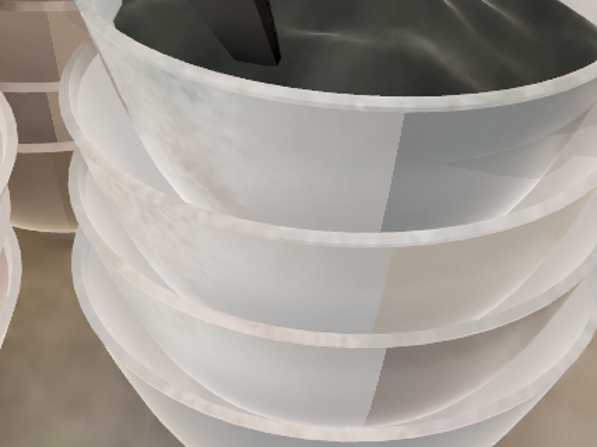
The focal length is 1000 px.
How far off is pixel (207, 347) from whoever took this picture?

about 0.201 metres

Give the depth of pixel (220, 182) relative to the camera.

about 0.189 metres

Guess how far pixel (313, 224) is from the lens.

about 0.190 metres

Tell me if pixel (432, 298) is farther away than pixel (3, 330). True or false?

false

